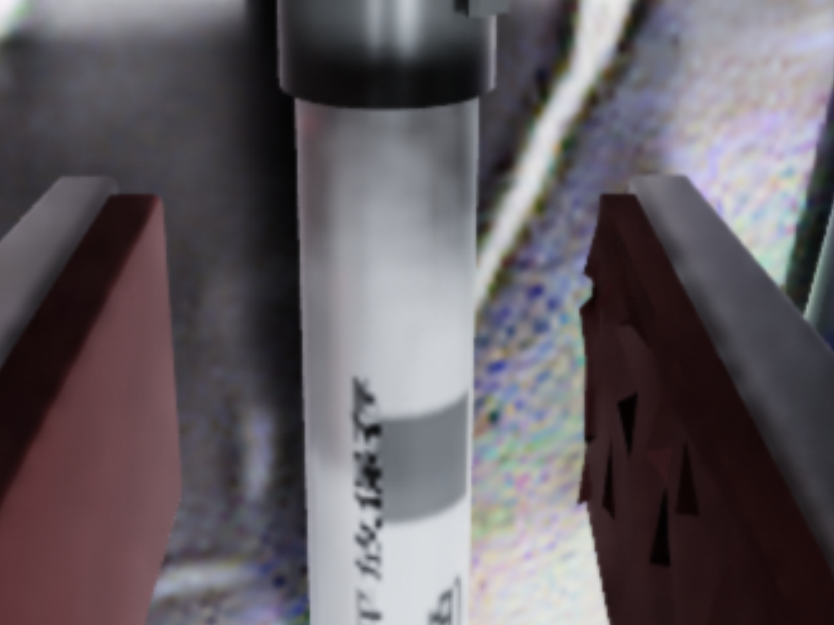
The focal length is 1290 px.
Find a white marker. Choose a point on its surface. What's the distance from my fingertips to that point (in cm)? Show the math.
Where the fingertips would meet: pixel (373, 348), depth ~ 8.2 cm
White marker: pixel (356, 301), depth ~ 8.9 cm
Forward = object depth - fingertip depth = 8.9 - 8.2 = 0.7 cm
Right of the fingertips ~ -0.1 cm
Down from the fingertips ~ -0.2 cm
Total distance = sqrt(forward**2 + right**2 + down**2) = sqrt(0.7**2 + (-0.1)**2 + (-0.2)**2) = 0.7 cm
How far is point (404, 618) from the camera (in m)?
0.097
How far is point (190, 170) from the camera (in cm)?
9.6
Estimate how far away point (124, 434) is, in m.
0.067
